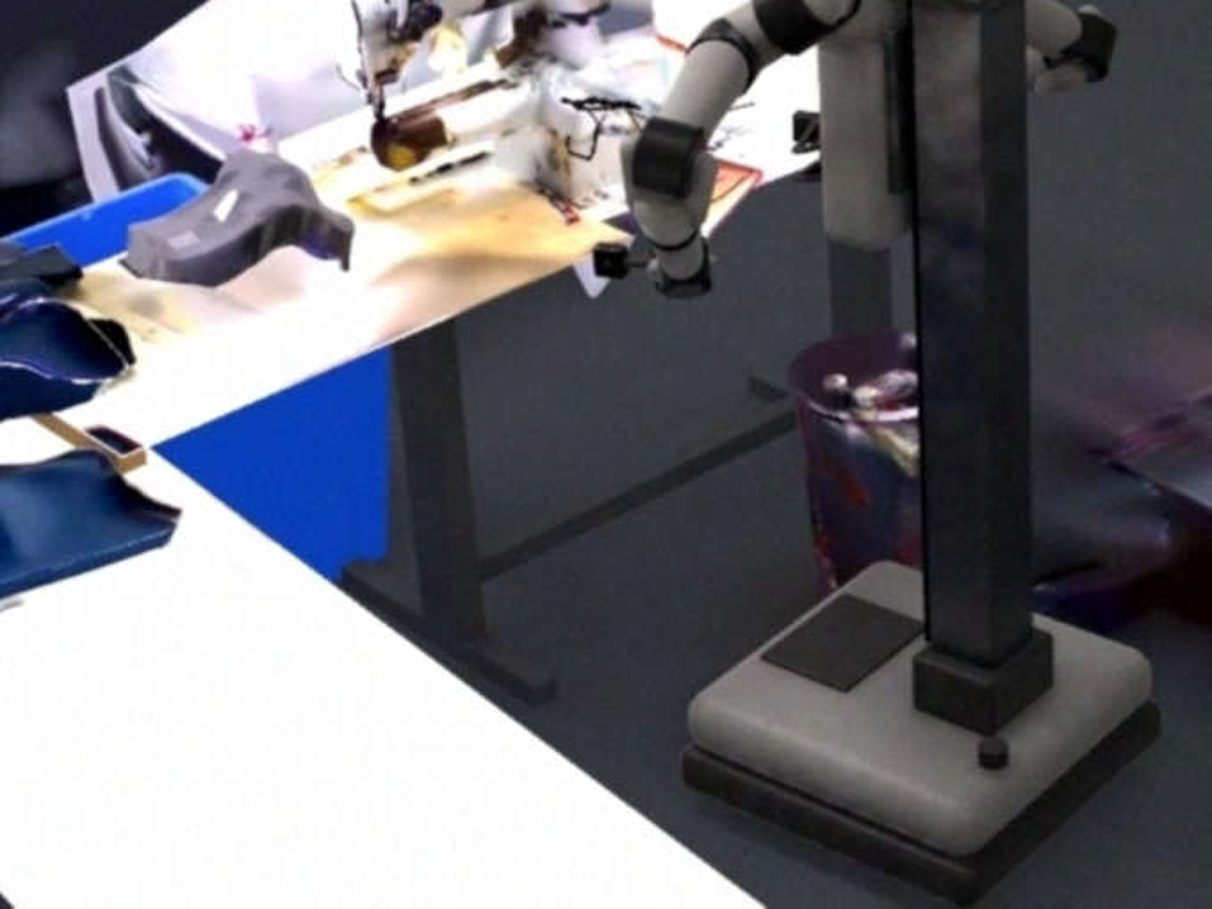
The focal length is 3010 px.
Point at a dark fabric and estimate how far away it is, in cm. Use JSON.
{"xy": [175, 250], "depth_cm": 388.7}
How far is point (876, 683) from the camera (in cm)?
409.3
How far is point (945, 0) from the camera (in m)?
3.58
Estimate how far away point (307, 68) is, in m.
5.29
